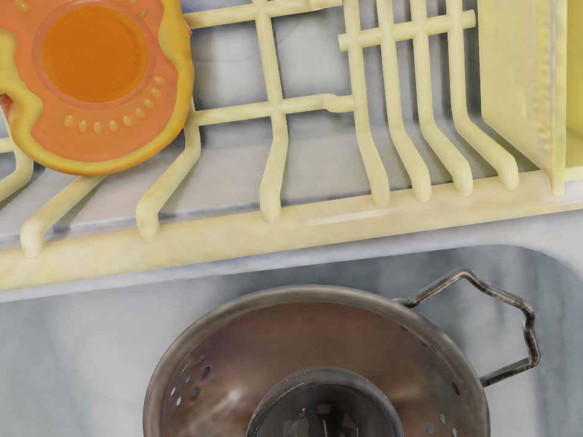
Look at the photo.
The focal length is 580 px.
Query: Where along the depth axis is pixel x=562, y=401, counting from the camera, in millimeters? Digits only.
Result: 174
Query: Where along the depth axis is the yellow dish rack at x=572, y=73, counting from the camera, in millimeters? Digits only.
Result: 121
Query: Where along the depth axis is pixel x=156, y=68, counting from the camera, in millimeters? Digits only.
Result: 137
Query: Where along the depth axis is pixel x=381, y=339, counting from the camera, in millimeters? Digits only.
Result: 184
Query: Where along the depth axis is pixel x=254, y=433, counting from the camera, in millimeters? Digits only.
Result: 124
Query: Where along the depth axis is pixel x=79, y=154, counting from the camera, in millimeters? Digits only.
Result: 143
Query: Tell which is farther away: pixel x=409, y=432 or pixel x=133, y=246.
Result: pixel x=409, y=432
